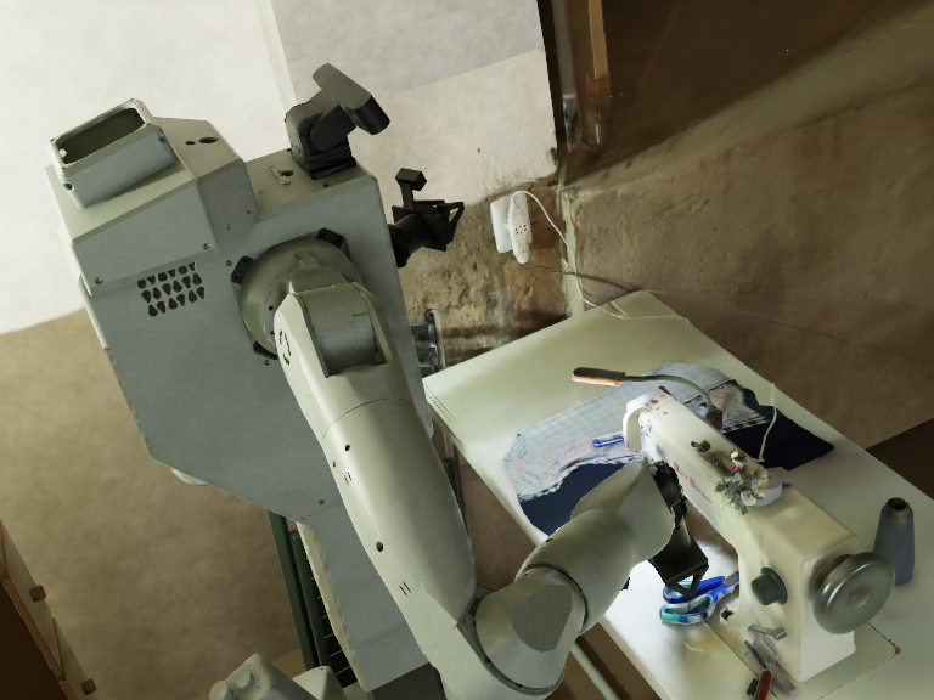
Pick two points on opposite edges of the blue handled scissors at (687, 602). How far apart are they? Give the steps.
True span ≈ 11.0 cm
Opposite edges: (660, 609), (730, 592)
Span in the image = √((730 - 660)² + (609 - 592)²) = 72 px
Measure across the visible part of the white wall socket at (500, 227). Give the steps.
True span ≈ 11.9 cm
Opposite edges: (499, 251), (502, 195)
Span in the image = √((502 - 499)² + (251 - 195)²) = 56 px
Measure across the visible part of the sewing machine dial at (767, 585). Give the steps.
True span ≈ 4.7 cm
Opposite edges: (760, 571), (776, 603)
Span in the image = √((776 - 760)² + (603 - 571)²) = 36 px
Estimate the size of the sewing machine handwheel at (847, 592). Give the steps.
True span ≈ 11.4 cm
Opposite edges: (817, 623), (883, 557)
Span in the image = √((883 - 817)² + (623 - 557)²) = 93 px
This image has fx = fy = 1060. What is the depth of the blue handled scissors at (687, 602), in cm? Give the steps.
Distance = focal length × true span / span in the image = 1060 × 11.0 / 72 = 161.9 cm
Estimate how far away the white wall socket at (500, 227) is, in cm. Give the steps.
Distance = focal length × true span / span in the image = 1060 × 11.9 / 56 = 225.2 cm
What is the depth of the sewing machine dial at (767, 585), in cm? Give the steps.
Distance = focal length × true span / span in the image = 1060 × 4.7 / 36 = 138.4 cm
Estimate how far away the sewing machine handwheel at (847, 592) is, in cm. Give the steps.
Distance = focal length × true span / span in the image = 1060 × 11.4 / 93 = 129.9 cm
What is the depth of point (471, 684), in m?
1.031
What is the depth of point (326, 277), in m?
1.279
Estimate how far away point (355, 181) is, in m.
1.335
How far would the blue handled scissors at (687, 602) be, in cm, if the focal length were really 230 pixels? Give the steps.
Distance = focal length × true span / span in the image = 230 × 11.0 / 72 = 35.1 cm
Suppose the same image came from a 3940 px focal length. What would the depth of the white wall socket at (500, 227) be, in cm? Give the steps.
Distance = focal length × true span / span in the image = 3940 × 11.9 / 56 = 837.2 cm
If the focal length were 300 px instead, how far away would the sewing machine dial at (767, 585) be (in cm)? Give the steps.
Distance = focal length × true span / span in the image = 300 × 4.7 / 36 = 39.2 cm
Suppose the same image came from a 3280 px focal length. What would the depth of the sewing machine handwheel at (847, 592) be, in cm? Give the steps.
Distance = focal length × true span / span in the image = 3280 × 11.4 / 93 = 402.1 cm
